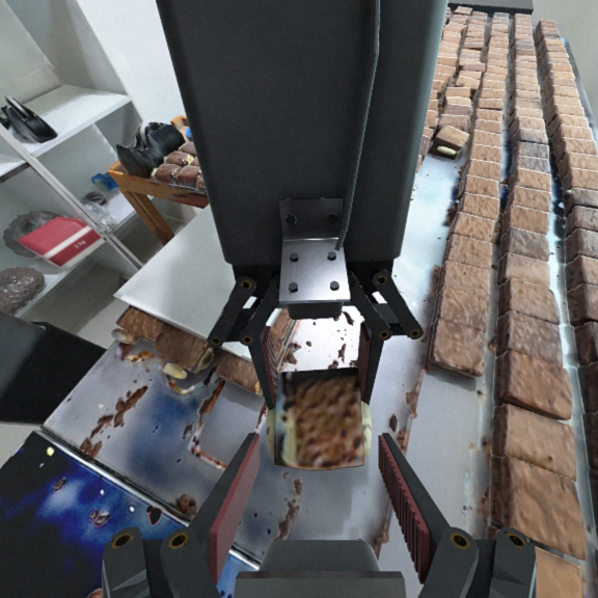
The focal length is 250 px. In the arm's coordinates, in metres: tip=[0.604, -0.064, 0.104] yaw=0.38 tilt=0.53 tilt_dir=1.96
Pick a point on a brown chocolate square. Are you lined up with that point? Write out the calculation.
Brown chocolate square: pixel (325, 427)
Spot straight below the gripper: (319, 441)
Offset right in the picture ~ 0.004 m
Offset up in the picture ~ 0.010 m
Picture right, in the arm's axes = (cos(yaw), sin(yaw)) = (cos(0.38), sin(0.38)) = (0.929, 0.371)
Picture up, in the arm's axes = (-sin(yaw), cos(yaw)) = (-0.371, 0.929)
Move = offset right * picture right + offset up * picture up = 0.004 * (0.929, 0.371) + 0.010 * (-0.371, 0.929) = (0.000, 0.011) m
Goal = tip + move = (0.604, -0.064) + (0.000, 0.011) = (0.604, -0.053) m
Distance to move = sqrt(0.000**2 + 0.011**2) = 0.011 m
Lined up (within 0.02 m)? 0.011 < 0.02, so yes
